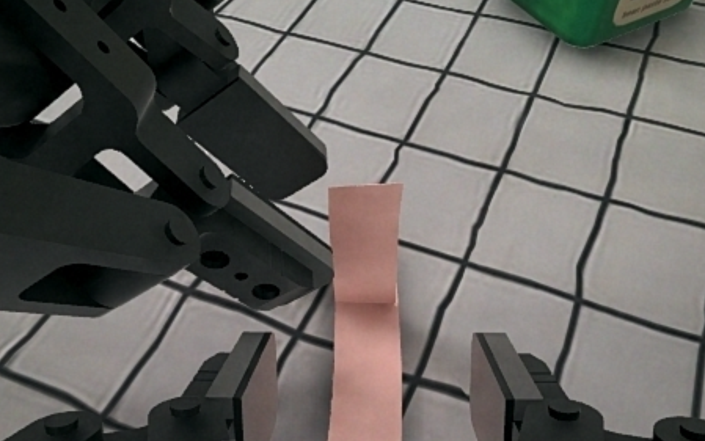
the pink strip @ (366, 347) range from camera:
20.0 centimeters
lens-to-pink note @ (366, 275) distance:
20.0 centimeters
camera-to-pixel (324, 206) distance:
24.5 centimeters
